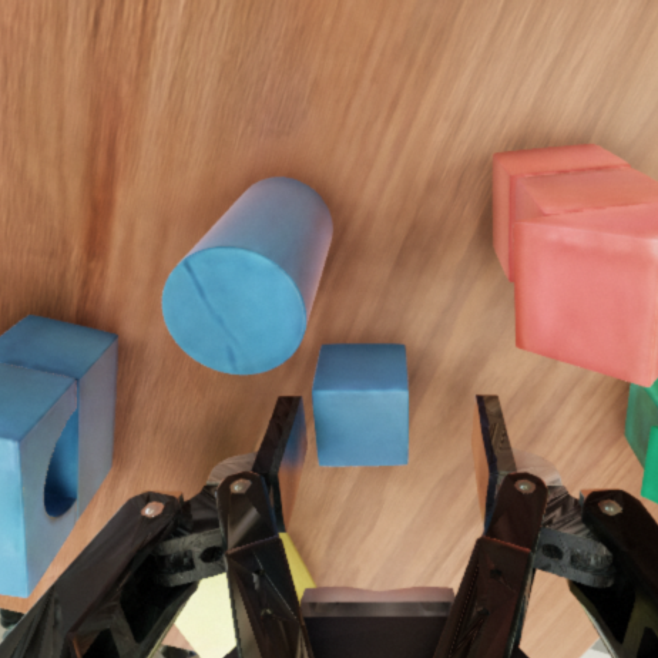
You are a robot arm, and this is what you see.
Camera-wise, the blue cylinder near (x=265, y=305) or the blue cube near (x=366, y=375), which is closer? The blue cylinder
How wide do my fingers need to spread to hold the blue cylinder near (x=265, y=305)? 2.9 centimeters
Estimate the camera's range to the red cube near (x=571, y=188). 12.1 centimeters
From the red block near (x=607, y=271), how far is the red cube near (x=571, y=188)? 3.1 centimeters
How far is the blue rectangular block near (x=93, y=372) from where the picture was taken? 17.0 centimeters
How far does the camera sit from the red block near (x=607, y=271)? 9.9 centimeters
